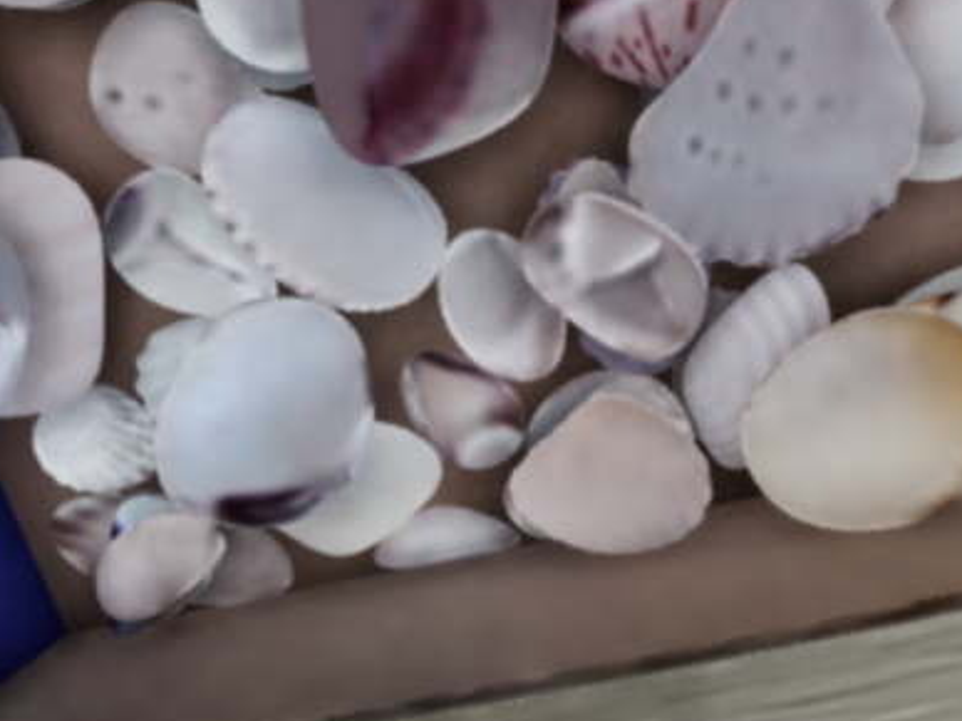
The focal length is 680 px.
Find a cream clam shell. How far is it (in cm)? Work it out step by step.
Position in the image: (896, 439)
Edge pixels: (816, 334), (946, 508)
Span in pixels = √((946 − 816)² + (508 − 334)²) = 217 px
Real span ≈ 2.7 cm
Distance = focal length × real span ÷ span in pixels = 680 × 2.7 ÷ 217 = 8.5 cm
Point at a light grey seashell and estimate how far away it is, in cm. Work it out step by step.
Position in the image: (846, 112)
Edge pixels: (699, 54), (893, 195)
Span in pixels = √((893 − 699)² + (195 − 54)²) = 240 px
Real span ≈ 2.9 cm
Distance = focal length × real span ÷ span in pixels = 680 × 2.9 ÷ 240 = 8.2 cm
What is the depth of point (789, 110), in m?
0.080
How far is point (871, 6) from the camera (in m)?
0.072
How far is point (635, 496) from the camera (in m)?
0.095
